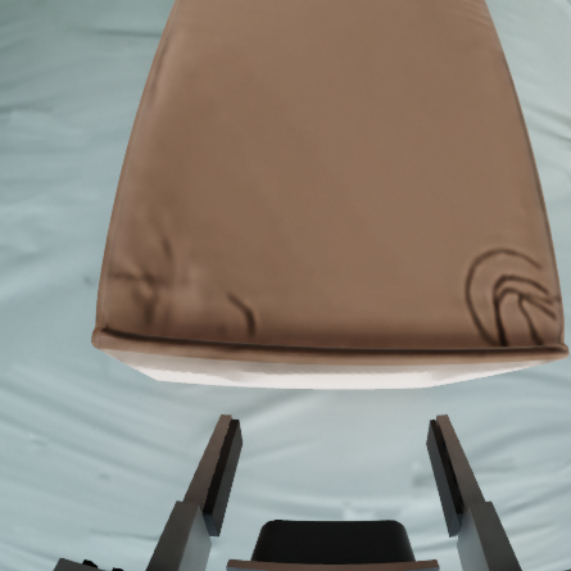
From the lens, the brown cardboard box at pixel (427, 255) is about 5 inches away.
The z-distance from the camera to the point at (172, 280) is 4 inches.
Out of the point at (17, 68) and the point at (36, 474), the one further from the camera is the point at (17, 68).
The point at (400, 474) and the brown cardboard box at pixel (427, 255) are 6 inches apart.
